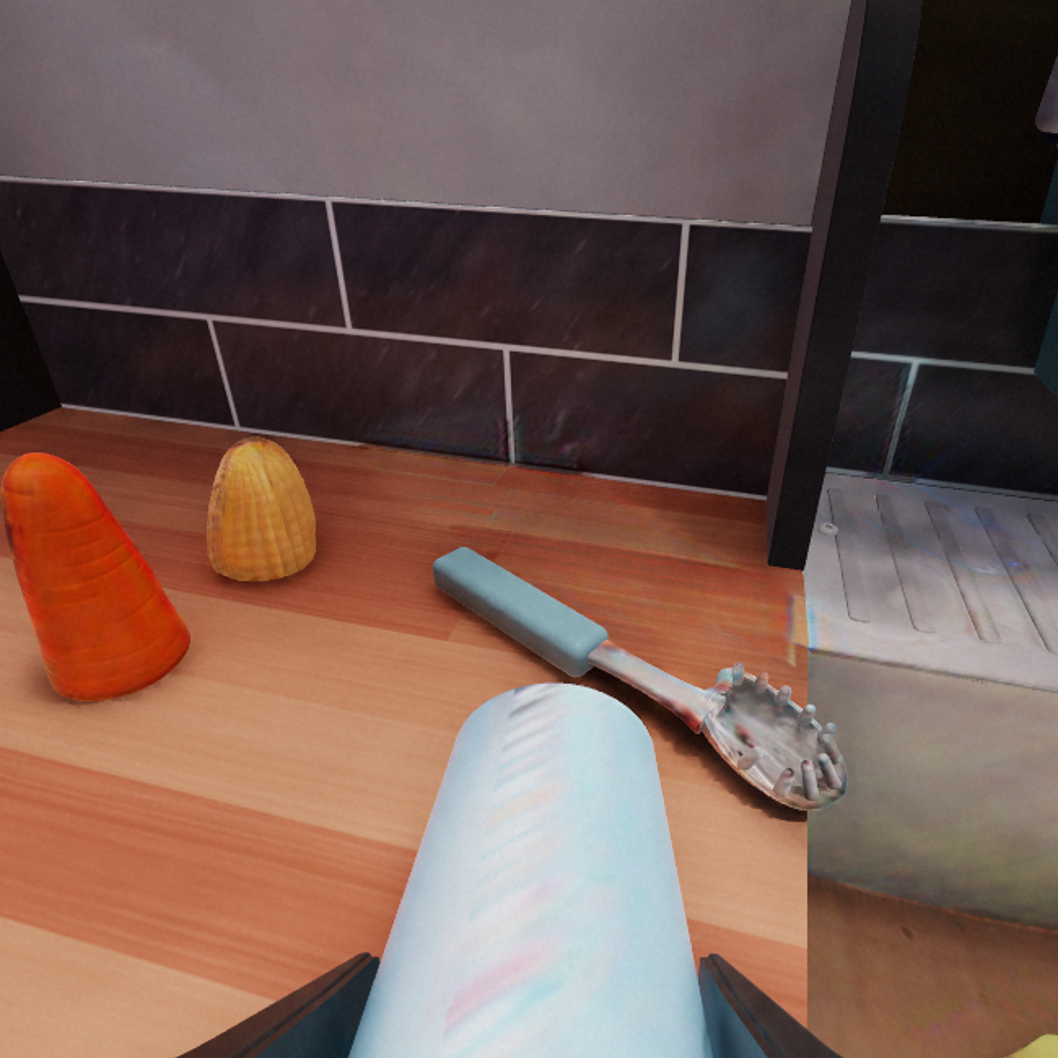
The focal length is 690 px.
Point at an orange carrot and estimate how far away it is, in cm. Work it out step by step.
Location: (96, 583)
Edge pixels: (5, 472), (140, 689)
Apparent span = sqrt((140 - 5)**2 + (689 - 472)**2) = 256 px
Physical span ~ 5.8 cm
Distance from the camera = focal length * physical span / apparent span = 690 * 5.8 / 256 = 15.6 cm
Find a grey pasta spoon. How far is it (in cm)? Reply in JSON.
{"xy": [796, 772], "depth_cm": 15.4}
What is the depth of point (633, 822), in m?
0.101
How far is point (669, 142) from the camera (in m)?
0.210
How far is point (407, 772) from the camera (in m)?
0.153
